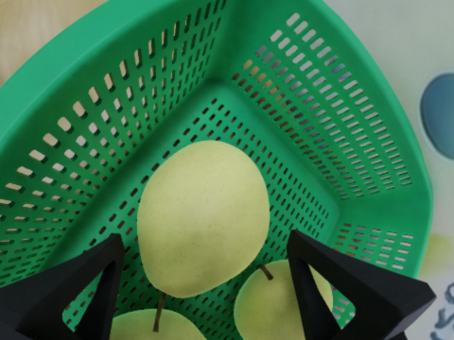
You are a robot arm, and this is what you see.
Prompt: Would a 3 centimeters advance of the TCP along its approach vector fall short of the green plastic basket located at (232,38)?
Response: Yes

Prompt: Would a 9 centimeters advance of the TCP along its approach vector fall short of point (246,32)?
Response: No

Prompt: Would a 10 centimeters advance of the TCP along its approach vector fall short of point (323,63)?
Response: No

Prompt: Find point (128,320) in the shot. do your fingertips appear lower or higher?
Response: Higher

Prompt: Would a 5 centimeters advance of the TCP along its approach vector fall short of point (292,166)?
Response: Yes

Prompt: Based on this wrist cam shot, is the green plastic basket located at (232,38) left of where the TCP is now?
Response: No

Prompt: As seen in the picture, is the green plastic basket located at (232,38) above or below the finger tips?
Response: Above

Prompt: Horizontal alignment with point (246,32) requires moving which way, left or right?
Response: Right

